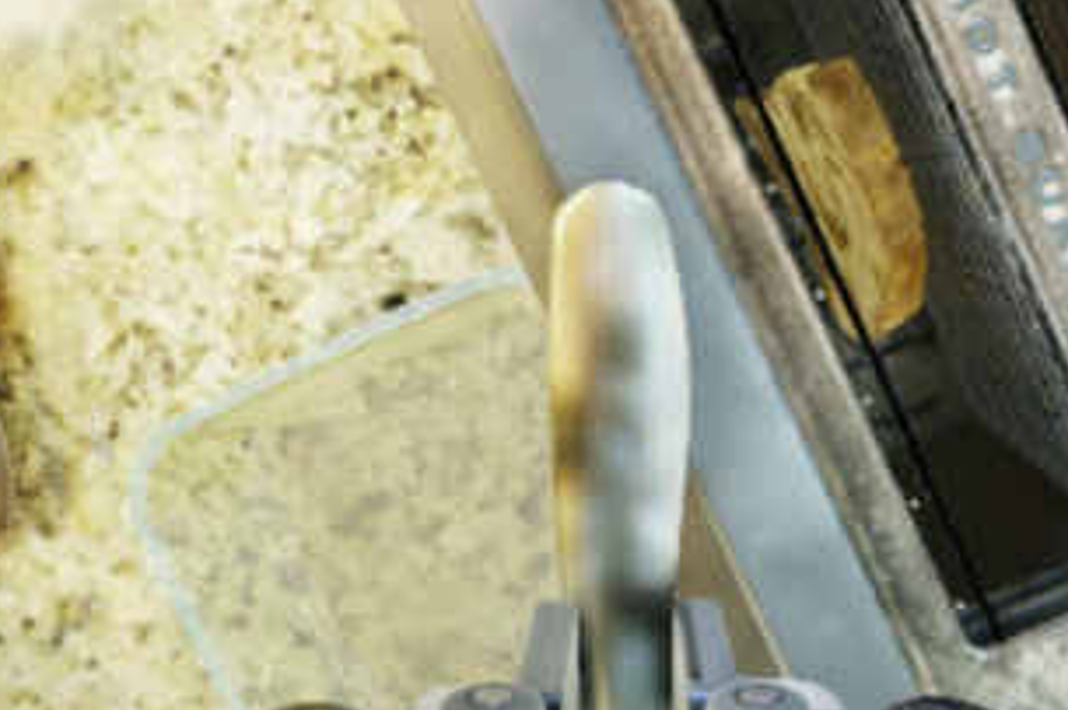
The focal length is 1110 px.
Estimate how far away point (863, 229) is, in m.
0.293
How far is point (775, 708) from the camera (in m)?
0.121
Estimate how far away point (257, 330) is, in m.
0.405
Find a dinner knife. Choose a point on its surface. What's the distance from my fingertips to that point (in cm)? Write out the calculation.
Where the fingertips would meet: pixel (624, 664), depth ≈ 17.0 cm
Dinner knife: pixel (632, 445), depth ≈ 16.0 cm
Ahead = object depth - fingertip depth = 16.0 - 17.0 = -1.0 cm
Right of the fingertips ≈ 0.1 cm
Down from the fingertips ≈ -3.5 cm
Distance = √(ahead² + right² + down²) = √((-1.0)² + 0.1² + (-3.5)²) = 3.6 cm
